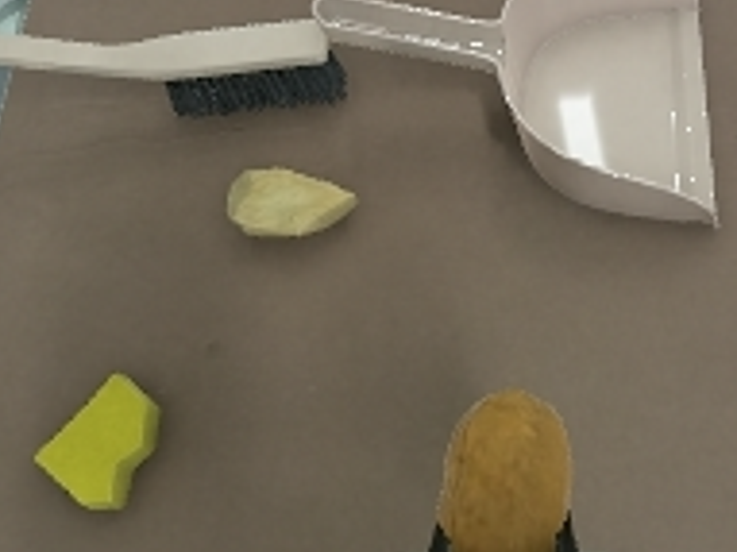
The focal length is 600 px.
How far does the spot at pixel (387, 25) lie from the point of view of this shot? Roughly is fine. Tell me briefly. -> Maybe 47 centimetres.
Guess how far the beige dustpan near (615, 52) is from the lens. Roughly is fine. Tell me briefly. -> Its depth is about 50 centimetres.
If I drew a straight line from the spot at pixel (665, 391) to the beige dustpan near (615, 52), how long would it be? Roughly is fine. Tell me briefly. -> My estimate is 30 centimetres.
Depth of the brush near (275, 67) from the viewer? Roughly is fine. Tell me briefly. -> 50 centimetres or so.
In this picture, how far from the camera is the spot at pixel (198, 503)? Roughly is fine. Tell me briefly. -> It's roughly 40 centimetres from the lens.
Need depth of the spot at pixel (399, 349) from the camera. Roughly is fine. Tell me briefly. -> Maybe 42 centimetres.
